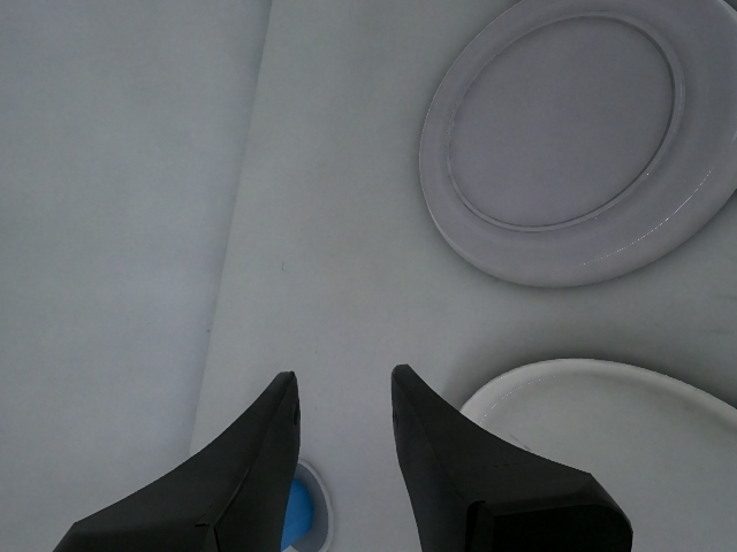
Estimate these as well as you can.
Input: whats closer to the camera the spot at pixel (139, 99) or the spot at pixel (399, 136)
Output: spot at pixel (399, 136)
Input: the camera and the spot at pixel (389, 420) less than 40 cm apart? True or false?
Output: true
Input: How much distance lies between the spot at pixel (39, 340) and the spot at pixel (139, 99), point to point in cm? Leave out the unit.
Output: 24.9
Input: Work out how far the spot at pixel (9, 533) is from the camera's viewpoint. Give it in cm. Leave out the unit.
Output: 37.3
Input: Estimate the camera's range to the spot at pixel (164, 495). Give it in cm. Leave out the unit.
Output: 5.8
